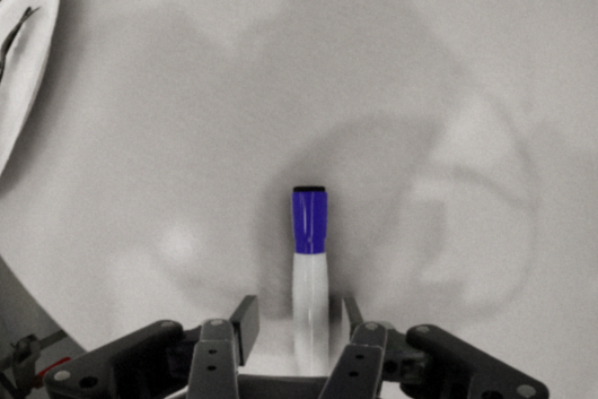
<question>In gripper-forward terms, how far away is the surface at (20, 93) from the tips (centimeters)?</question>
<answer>0.6 cm</answer>
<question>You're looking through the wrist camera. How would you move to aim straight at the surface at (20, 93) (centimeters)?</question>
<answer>Left: 25.0 cm and up: 16.2 cm</answer>
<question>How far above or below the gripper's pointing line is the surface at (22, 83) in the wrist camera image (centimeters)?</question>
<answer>Up: 17.2 cm</answer>
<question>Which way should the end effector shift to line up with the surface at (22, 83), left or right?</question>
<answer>Left</answer>
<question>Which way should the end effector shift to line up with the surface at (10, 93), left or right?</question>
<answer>Left</answer>
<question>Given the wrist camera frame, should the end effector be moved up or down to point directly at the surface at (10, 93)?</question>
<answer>Up</answer>
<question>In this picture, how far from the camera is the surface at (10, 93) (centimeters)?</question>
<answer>14.4 cm</answer>
